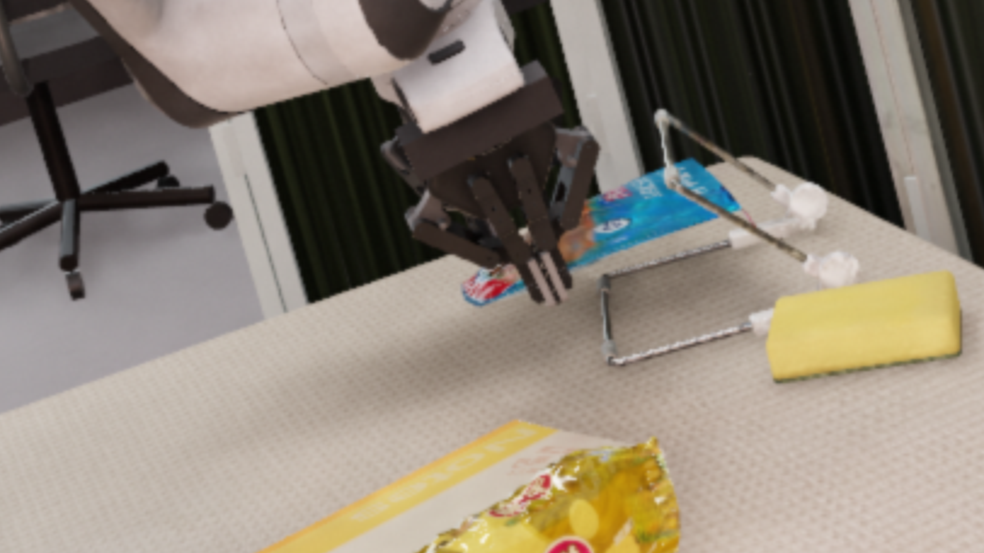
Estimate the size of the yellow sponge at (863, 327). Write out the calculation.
Real span ≈ 11.2 cm
Endpoints: (766, 342), (961, 312)
Span in pixels = sqrt((961 - 766)^2 + (342 - 312)^2) = 197 px
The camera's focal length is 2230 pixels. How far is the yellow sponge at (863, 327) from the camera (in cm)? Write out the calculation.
Distance = focal length * real span / span in pixels = 2230 * 11.2 / 197 = 126.8 cm
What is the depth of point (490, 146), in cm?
124.6
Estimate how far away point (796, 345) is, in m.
1.26
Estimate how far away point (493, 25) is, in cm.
124.9
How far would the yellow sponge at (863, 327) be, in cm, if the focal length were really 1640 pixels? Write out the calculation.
Distance = focal length * real span / span in pixels = 1640 * 11.2 / 197 = 93.2 cm
